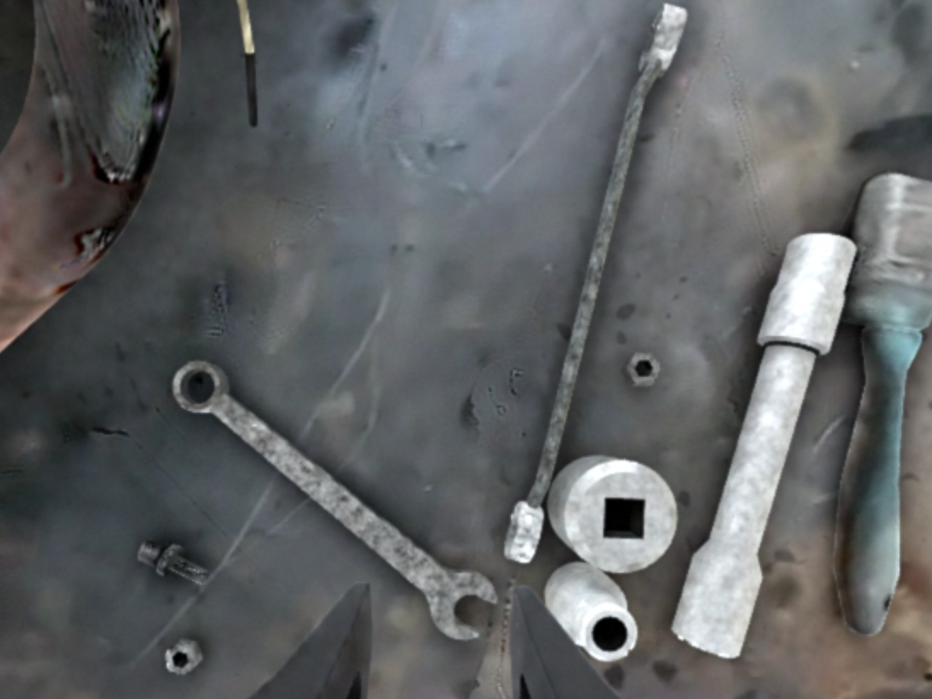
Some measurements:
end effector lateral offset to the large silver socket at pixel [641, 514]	64 mm to the right.
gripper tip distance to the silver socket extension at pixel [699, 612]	130 mm.
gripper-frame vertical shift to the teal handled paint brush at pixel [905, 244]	42 mm up.
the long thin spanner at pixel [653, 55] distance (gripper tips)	202 mm.
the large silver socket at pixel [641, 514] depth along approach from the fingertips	74 mm.
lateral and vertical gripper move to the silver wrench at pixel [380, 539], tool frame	23 mm to the left and 54 mm down.
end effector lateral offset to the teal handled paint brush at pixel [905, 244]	162 mm to the right.
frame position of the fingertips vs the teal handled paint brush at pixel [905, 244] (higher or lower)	Lower.
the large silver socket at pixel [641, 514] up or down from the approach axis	Down.
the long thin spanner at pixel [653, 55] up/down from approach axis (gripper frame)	101 mm up.
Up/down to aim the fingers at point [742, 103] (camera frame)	Up.
